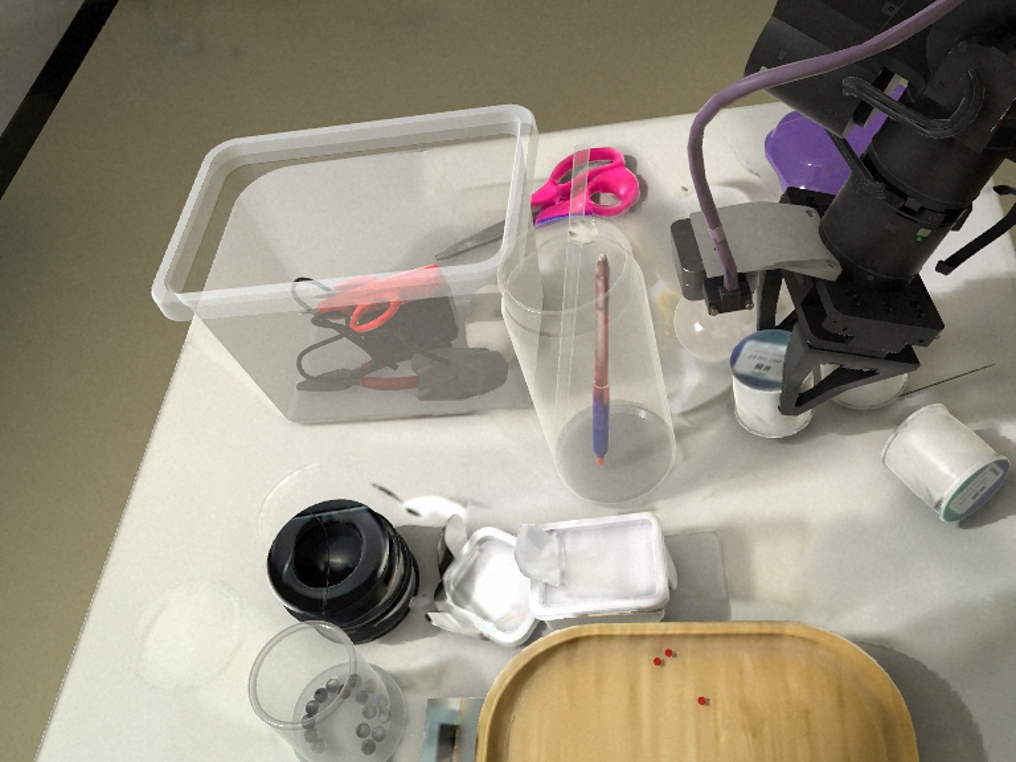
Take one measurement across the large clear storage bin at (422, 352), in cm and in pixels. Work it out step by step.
Actual size ≈ 19.6 cm
Edge pixels: (339, 126), (357, 417)
Size in pixels = √((357 - 339)² + (417 - 126)²) = 292 px
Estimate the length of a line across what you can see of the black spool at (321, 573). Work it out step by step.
Actual size ≈ 7.3 cm
Edge pixels: (286, 609), (379, 516)
Size in pixels = √((379 - 286)² + (609 - 516)²) = 132 px
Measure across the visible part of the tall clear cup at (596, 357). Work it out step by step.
Actual size ≈ 7.3 cm
Edge pixels: (525, 382), (655, 338)
Size in pixels = √((655 - 525)² + (382 - 338)²) = 137 px
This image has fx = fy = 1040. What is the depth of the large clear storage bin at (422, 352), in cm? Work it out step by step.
Depth = focal length × actual size / size in pixels = 1040 × 19.6 / 292 = 69.8 cm
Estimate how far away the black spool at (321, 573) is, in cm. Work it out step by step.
Depth = focal length × actual size / size in pixels = 1040 × 7.3 / 132 = 57.5 cm
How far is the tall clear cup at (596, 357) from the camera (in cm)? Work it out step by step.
Depth = focal length × actual size / size in pixels = 1040 × 7.3 / 137 = 55.4 cm
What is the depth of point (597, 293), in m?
0.57
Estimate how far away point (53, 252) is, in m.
2.22
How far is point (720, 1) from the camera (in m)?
2.25
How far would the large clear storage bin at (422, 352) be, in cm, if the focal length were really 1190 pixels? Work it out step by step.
Depth = focal length × actual size / size in pixels = 1190 × 19.6 / 292 = 79.9 cm
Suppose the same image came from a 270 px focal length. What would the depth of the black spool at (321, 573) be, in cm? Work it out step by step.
Depth = focal length × actual size / size in pixels = 270 × 7.3 / 132 = 14.9 cm
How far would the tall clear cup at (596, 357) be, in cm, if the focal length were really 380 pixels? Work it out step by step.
Depth = focal length × actual size / size in pixels = 380 × 7.3 / 137 = 20.2 cm
